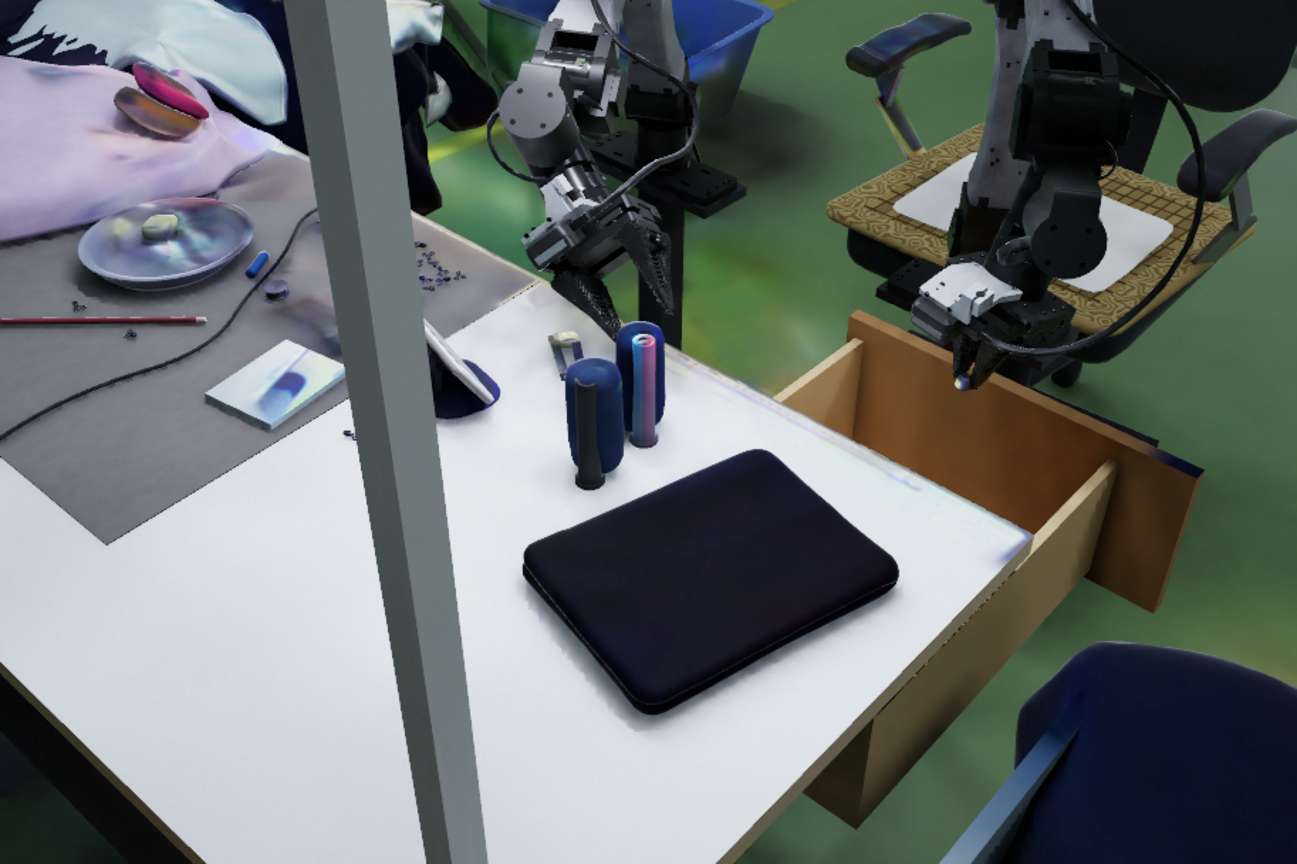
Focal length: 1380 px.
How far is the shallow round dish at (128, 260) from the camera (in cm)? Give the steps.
True size ≈ 16.2 cm
Edge pixels: (81, 261), (254, 226)
Size in the image = √((254 − 81)² + (261 − 226)²) = 177 px
Depth = focal length × true size / size in the image = 1380 × 16.2 / 177 = 126.3 cm
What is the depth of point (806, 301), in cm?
269.7
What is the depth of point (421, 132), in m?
1.896
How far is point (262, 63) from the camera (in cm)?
163.0
